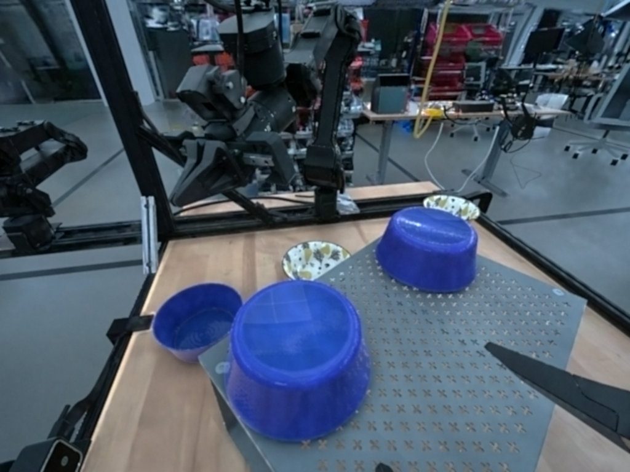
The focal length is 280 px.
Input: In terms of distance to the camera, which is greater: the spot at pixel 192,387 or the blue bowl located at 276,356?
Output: The spot at pixel 192,387
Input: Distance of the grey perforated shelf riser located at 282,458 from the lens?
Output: 176 mm
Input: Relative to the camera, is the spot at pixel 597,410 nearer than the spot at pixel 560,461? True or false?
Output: True
